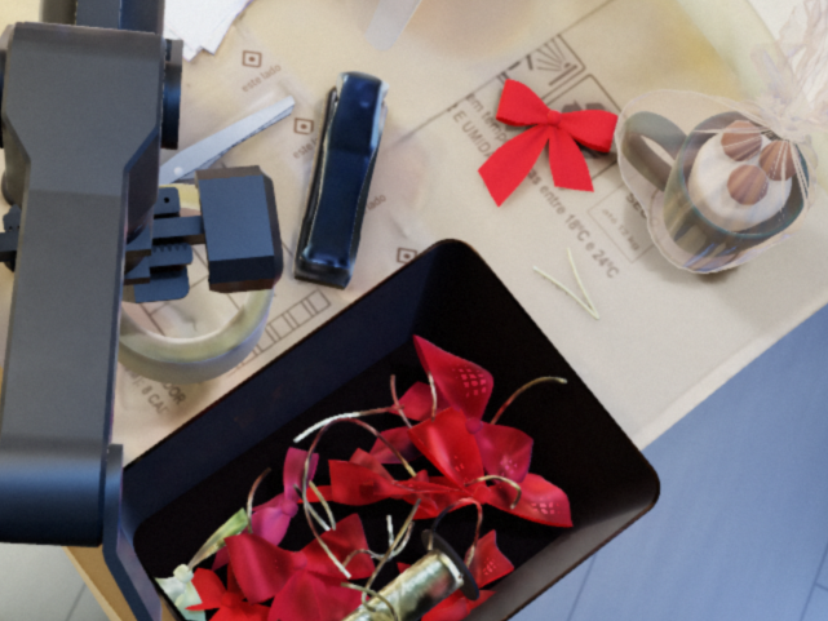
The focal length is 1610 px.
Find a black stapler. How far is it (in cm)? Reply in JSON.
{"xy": [355, 134], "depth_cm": 99.7}
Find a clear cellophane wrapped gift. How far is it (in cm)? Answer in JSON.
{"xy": [702, 156], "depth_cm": 96.5}
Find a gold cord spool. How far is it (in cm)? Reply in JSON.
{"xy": [411, 598], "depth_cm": 94.6}
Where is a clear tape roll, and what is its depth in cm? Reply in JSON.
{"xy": [217, 360], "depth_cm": 89.2}
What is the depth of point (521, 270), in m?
1.05
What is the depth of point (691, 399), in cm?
105.0
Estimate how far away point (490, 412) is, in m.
1.02
